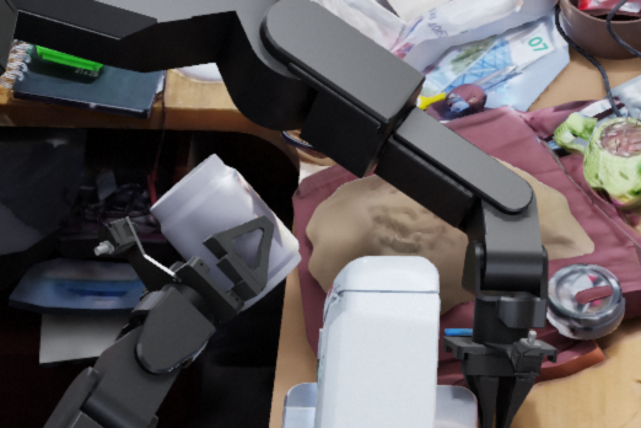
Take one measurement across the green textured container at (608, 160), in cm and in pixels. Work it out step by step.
True span ≈ 8.9 cm
Opposite edges: (608, 202), (609, 119)
Span in the image = √((609 − 608)² + (202 − 119)²) = 83 px
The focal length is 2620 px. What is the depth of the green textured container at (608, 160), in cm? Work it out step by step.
Distance = focal length × true span ÷ span in the image = 2620 × 8.9 ÷ 83 = 280.9 cm
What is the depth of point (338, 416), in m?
2.281
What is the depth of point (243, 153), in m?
3.705
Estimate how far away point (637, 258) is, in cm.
274.0
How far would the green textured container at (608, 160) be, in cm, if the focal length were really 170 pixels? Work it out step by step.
Distance = focal length × true span ÷ span in the image = 170 × 8.9 ÷ 83 = 18.2 cm
